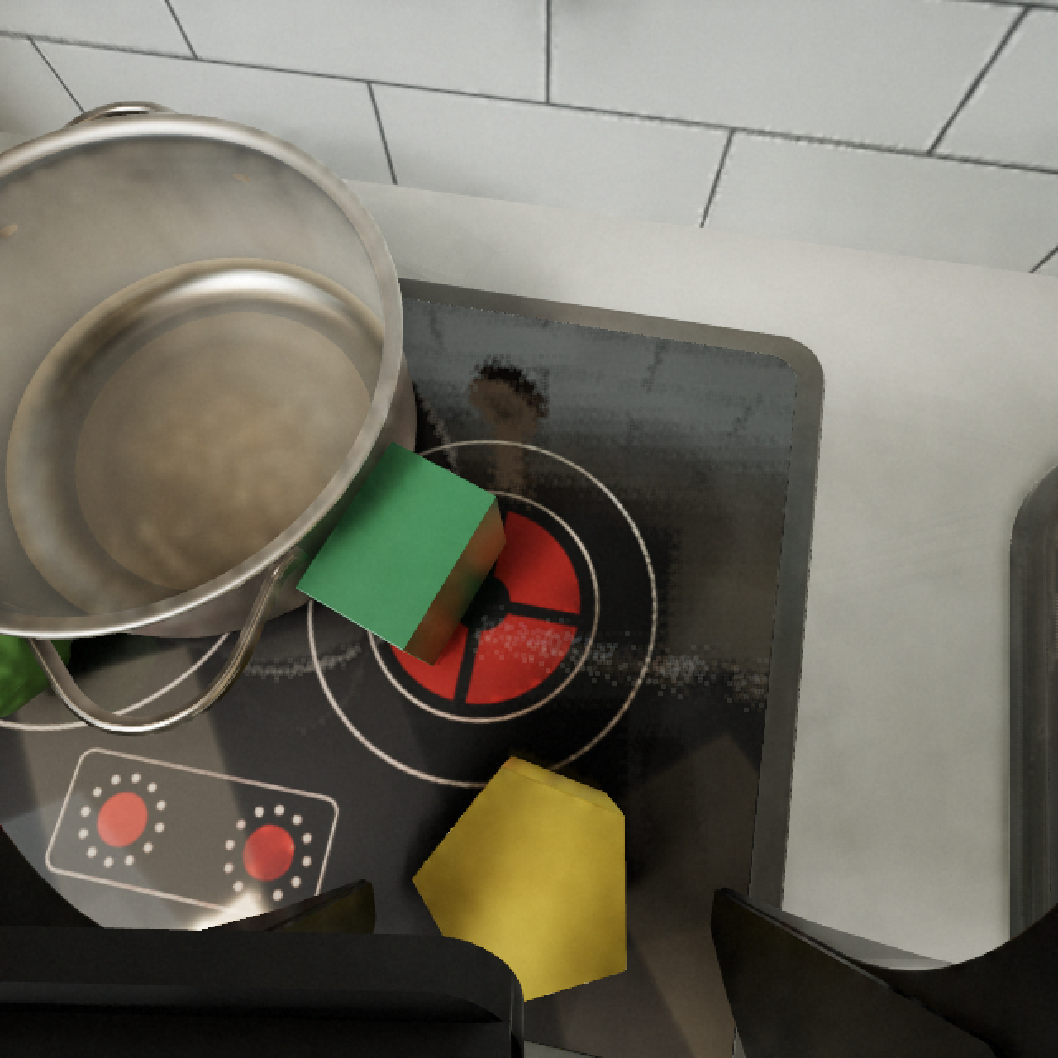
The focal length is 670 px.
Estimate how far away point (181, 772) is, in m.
0.17
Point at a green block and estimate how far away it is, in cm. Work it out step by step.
Location: (405, 531)
Edges: (363, 628), (454, 474)
Size in pixels = √((454 - 363)² + (628 - 474)²) = 179 px
Real size ≈ 3.7 cm
Depth = focal length · real size / size in pixels = 670 · 3.7 / 179 = 13.8 cm
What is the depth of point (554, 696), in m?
0.17
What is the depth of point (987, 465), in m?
0.19
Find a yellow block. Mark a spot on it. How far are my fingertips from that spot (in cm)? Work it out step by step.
Where the fingertips would meet: pixel (542, 901), depth ≈ 14.5 cm
Yellow block: pixel (569, 876), depth ≈ 12.1 cm
Forward = object depth - fingertip depth = 12.1 - 14.5 = -2.4 cm
Right of the fingertips ≈ 0.4 cm
Down from the fingertips ≈ -1.8 cm
Distance = √(forward² + right² + down²) = √((-2.4)² + 0.4² + (-1.8)²) = 3.0 cm
